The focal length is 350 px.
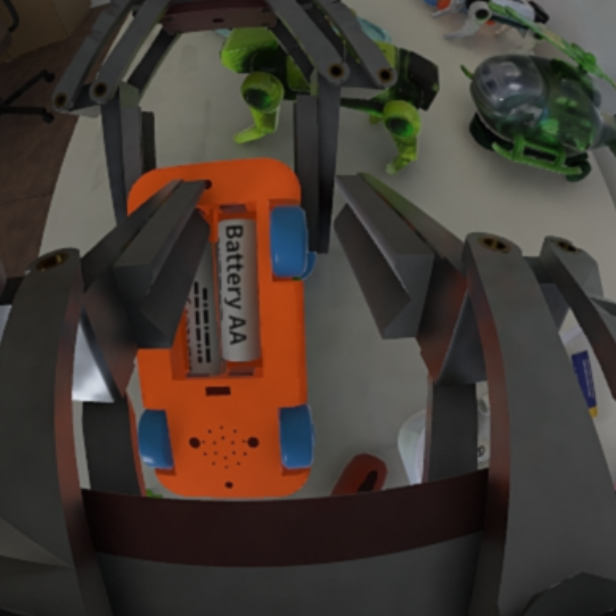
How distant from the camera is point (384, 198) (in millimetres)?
86

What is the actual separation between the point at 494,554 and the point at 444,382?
0.047 m

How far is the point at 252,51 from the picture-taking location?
0.506 ft

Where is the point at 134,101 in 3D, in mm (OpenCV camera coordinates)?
(-72, -87, 115)

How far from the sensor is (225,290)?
0.116 m

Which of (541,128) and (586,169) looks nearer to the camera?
(541,128)

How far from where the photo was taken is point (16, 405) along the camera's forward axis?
21 millimetres

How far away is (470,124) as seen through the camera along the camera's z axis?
24.1cm

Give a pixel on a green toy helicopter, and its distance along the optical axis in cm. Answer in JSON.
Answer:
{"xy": [516, 94], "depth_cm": 17.3}

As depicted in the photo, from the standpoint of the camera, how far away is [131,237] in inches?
2.49

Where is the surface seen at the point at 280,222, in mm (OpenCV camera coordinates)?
(-8, -27, 107)

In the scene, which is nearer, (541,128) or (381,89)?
(381,89)

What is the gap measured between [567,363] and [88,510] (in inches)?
1.72

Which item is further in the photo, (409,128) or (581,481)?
(409,128)

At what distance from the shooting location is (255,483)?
0.121 meters

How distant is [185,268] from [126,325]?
0.028m

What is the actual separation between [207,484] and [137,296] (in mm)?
94

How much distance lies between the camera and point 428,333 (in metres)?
0.064
